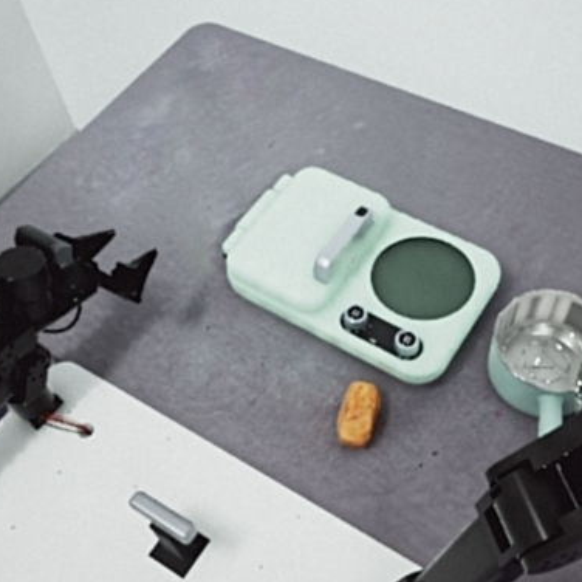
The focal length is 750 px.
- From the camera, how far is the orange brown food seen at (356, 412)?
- ~39.7 inches
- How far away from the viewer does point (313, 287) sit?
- ~42.9 inches
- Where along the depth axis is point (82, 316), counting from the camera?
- ~47.4 inches
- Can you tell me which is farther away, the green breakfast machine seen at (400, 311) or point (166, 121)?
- point (166, 121)
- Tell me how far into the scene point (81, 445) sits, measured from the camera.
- ~42.0 inches
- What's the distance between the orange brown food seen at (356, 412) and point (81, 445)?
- ~15.6 inches
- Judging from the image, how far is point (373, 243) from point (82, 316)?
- ~18.7 inches
